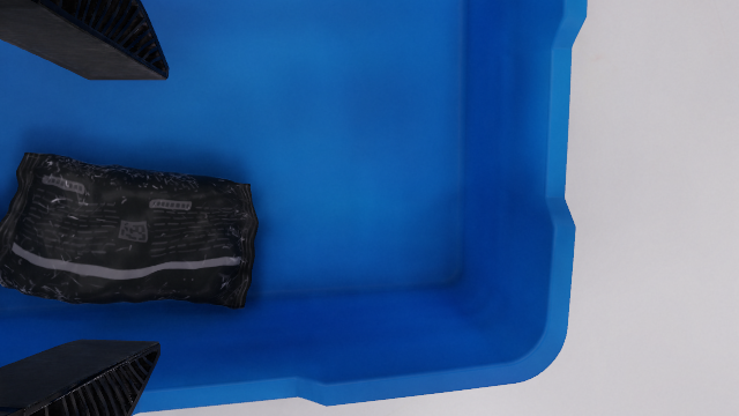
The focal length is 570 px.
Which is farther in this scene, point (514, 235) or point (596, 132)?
point (596, 132)

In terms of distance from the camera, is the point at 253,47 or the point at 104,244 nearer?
the point at 104,244

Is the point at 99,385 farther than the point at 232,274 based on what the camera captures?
No

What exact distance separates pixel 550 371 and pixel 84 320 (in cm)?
27.0

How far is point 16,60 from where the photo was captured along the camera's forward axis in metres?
0.273

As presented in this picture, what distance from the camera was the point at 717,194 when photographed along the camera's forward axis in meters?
0.362

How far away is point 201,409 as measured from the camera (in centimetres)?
32.1

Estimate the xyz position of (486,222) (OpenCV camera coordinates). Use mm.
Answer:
(62, 8, 304)

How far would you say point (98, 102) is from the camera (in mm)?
283

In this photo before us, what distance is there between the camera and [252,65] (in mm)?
294

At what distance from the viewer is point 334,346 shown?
275 mm

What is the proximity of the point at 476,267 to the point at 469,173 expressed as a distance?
52mm

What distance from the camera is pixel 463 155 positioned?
320mm

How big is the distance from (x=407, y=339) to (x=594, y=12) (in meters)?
0.212

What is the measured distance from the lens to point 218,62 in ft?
0.953

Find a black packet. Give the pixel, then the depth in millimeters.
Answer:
(82, 221), 269 millimeters

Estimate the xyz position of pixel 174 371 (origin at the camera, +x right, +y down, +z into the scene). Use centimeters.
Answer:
(-8.6, 7.2, 25.3)

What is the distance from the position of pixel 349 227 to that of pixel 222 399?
0.112 metres
